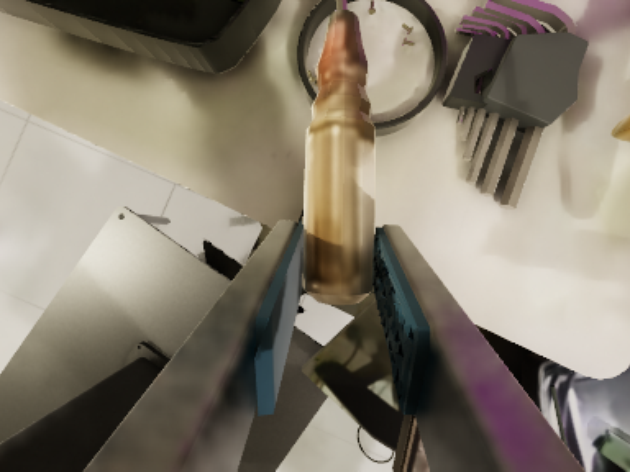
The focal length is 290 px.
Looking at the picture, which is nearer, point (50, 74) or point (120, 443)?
point (120, 443)

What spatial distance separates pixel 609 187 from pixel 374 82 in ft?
0.51

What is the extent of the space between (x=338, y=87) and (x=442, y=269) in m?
0.13

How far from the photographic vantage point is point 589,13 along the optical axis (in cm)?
16.4

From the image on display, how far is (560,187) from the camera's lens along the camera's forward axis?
16.5 centimetres

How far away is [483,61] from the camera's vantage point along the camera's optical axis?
0.16 metres

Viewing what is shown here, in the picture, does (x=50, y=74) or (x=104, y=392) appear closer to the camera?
(x=50, y=74)

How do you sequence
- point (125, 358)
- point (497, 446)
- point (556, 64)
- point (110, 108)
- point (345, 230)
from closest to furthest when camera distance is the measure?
point (497, 446), point (345, 230), point (556, 64), point (110, 108), point (125, 358)

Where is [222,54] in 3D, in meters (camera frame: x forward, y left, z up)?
(0.162, 0.050, 0.101)

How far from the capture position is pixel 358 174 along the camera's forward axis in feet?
0.26

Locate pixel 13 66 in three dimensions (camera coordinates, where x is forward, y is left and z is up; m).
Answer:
(0.188, 0.185, 0.105)

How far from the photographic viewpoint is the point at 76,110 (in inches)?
7.28

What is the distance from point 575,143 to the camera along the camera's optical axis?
0.16 metres

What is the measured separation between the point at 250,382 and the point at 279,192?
0.459 ft

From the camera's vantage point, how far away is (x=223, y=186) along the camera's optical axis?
7.03 inches

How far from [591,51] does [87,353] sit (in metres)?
0.84

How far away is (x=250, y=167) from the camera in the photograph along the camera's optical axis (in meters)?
0.18
